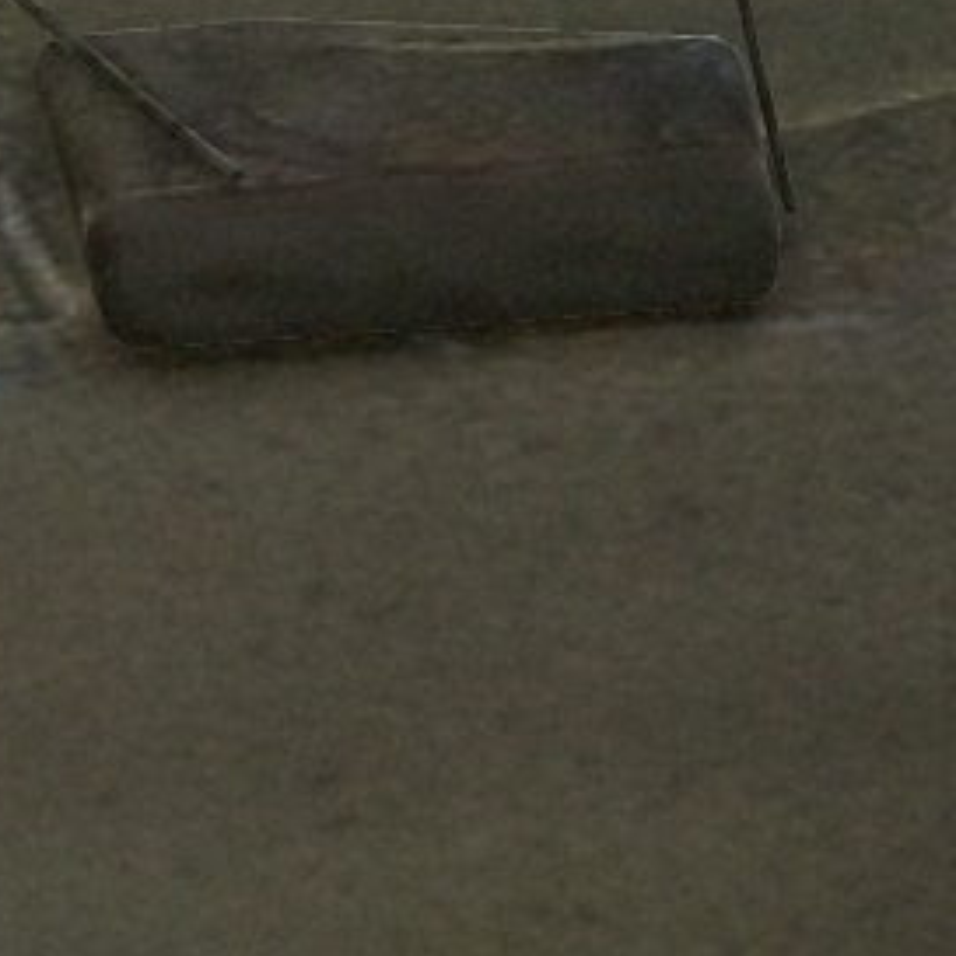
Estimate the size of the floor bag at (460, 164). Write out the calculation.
Physical size ≈ 32.9 cm
Opposite edges: (63, 194), (762, 142)
Size in pixels = √((762 - 63)² + (194 - 142)²) = 701 px
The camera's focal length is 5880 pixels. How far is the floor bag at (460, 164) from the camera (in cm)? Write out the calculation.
Distance = focal length × physical size / size in pixels = 5880 × 32.9 / 701 = 276.0 cm
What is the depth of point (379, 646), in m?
2.547
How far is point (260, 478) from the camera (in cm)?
265.9
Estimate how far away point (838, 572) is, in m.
2.560
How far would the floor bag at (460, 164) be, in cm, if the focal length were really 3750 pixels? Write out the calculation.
Distance = focal length × physical size / size in pixels = 3750 × 32.9 / 701 = 176.0 cm
